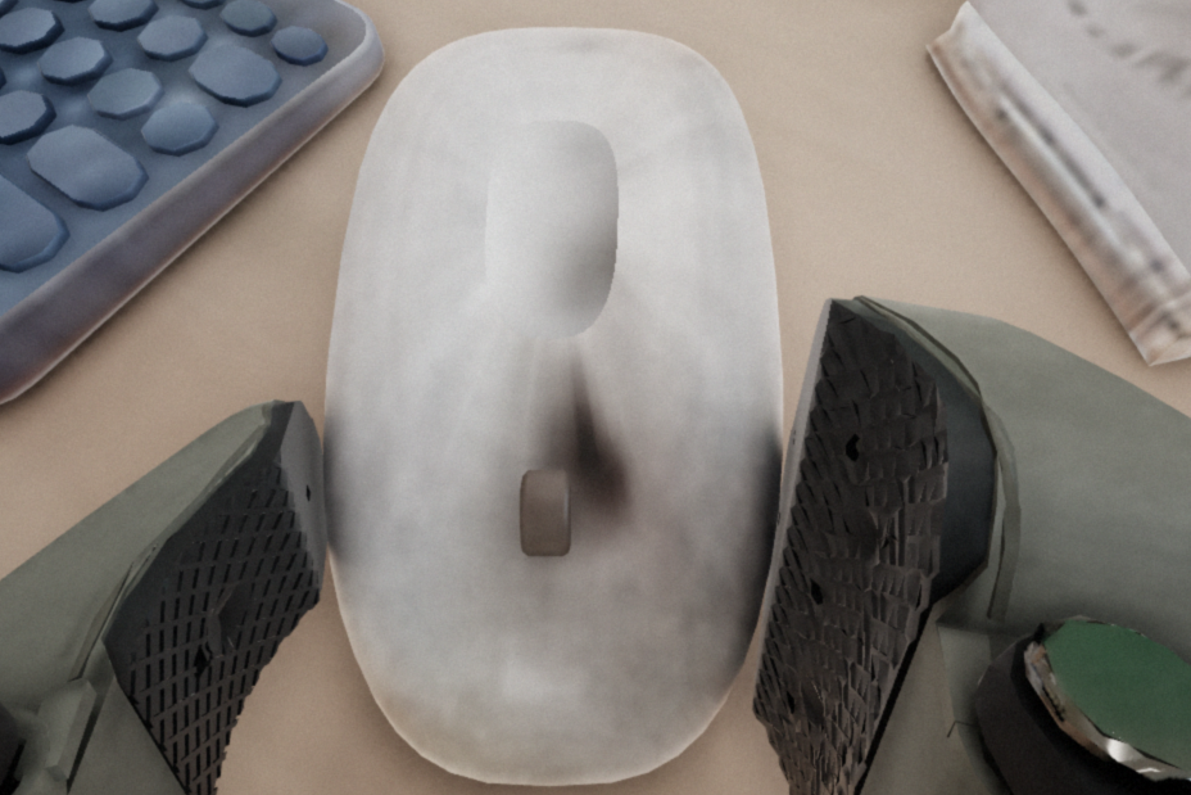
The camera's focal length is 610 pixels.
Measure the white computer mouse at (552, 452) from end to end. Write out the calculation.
True size ≈ 11.0 cm
Endpoints: (552, 27), (552, 785)
Size in the image = 785 − 27 = 758 px
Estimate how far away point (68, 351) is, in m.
0.126
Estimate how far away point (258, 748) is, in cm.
10.0
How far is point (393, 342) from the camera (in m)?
0.074
